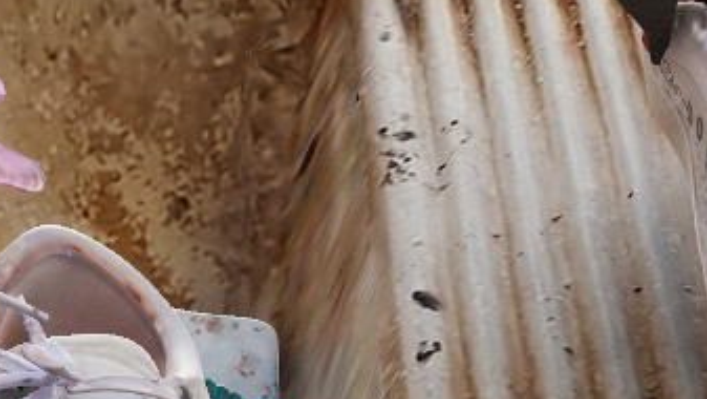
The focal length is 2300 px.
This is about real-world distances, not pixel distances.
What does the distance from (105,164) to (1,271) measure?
1.333 feet

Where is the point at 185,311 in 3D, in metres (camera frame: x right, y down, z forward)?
(-0.069, 0.046, 0.940)

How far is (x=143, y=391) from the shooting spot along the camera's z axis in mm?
517

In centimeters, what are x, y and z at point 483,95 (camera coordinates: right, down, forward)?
(5.0, -4.0, 89.4)

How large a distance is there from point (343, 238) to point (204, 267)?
9.8 cm

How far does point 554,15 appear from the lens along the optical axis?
2.999 ft

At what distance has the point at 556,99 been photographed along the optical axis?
87.7 centimetres

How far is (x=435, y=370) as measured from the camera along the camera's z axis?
2.581 feet

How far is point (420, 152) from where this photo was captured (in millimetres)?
876

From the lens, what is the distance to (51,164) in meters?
0.97

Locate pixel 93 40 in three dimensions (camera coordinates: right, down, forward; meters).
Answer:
(-0.112, -0.068, 0.982)

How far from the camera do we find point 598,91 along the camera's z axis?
87.8cm

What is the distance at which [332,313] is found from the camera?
901mm

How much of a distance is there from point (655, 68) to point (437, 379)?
0.13 metres

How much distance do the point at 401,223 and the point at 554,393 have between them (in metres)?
0.11

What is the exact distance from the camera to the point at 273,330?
0.94 meters
